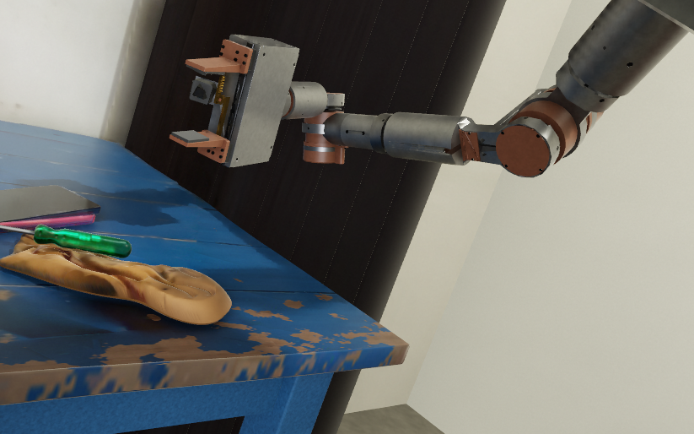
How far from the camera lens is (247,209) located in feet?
4.51

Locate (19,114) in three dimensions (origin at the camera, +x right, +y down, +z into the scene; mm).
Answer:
(-577, -181, 1083)

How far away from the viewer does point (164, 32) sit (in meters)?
1.19

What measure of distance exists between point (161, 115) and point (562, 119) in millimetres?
726

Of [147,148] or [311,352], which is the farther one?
[147,148]

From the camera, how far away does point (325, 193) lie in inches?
59.84

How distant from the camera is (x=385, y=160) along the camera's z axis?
5.320 ft

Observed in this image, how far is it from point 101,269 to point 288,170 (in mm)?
882

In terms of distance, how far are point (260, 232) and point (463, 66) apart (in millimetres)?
694

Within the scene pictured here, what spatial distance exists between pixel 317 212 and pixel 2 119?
28.26 inches

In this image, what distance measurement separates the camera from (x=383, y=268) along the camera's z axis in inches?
70.11

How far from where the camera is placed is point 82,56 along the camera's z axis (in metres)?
1.12

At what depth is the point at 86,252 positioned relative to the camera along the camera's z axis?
584mm

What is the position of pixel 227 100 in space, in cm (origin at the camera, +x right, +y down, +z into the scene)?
(-13.6, -13.2, 71.9)

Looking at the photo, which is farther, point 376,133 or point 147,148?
point 147,148

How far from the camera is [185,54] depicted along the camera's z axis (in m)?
1.14

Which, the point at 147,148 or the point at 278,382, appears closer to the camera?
the point at 278,382
